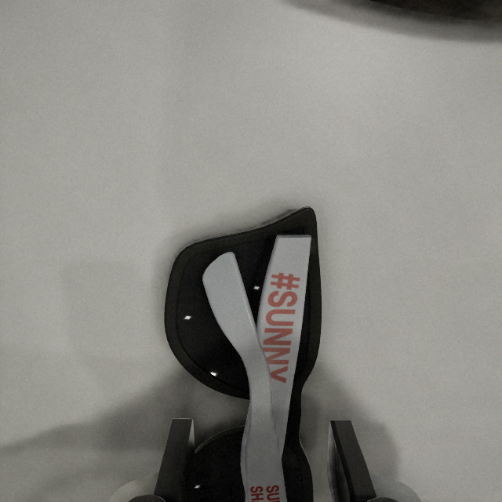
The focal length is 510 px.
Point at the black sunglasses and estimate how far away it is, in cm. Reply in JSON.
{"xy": [267, 289], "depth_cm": 14.1}
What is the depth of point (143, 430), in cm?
17.7
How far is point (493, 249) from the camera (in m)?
0.16
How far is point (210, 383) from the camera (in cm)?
16.8
